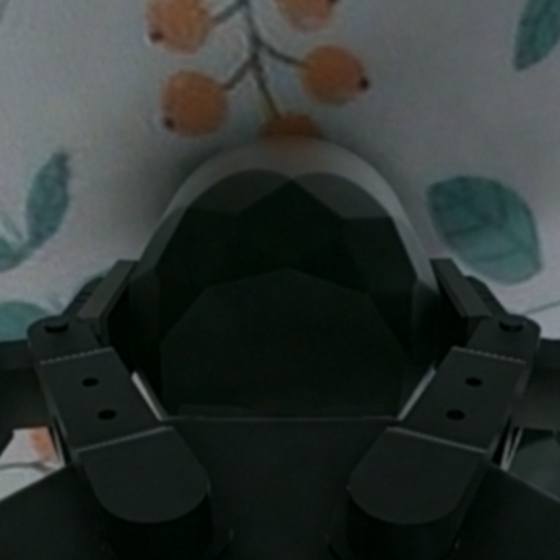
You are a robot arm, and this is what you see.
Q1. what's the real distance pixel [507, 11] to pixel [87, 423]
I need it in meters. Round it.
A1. 0.15 meters

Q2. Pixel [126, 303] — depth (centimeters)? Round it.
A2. 13 centimeters

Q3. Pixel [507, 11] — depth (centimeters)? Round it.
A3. 15 centimeters

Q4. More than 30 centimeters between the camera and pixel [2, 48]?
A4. No

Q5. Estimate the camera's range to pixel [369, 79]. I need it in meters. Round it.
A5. 0.16 meters

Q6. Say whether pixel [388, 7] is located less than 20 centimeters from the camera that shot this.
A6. Yes

